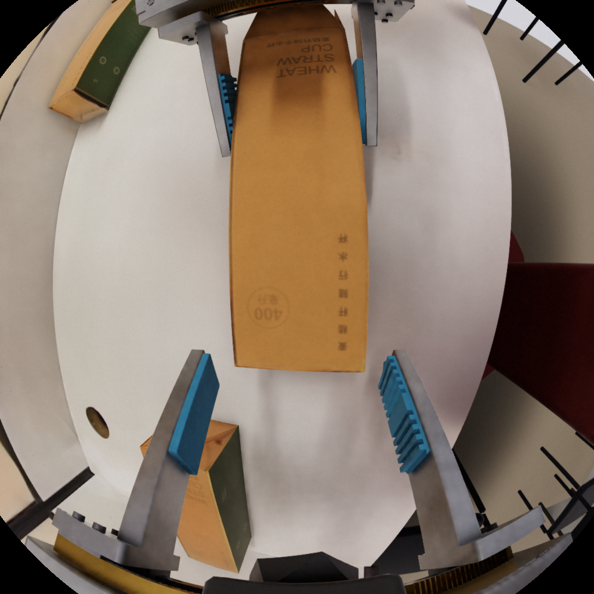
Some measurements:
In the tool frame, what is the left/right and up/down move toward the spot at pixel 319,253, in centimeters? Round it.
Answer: You'd move 1 centimeter right and 4 centimeters up.
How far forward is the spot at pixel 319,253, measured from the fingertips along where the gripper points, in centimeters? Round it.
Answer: 3 centimeters.
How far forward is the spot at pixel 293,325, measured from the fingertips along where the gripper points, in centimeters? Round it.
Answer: 2 centimeters.
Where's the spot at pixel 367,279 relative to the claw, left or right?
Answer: Right.
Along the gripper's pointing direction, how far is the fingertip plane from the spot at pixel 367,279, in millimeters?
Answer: 25 millimeters.
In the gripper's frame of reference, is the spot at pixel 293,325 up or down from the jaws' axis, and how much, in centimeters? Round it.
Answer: Up 1 centimeter.
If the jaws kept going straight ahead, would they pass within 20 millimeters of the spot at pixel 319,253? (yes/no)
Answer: No.
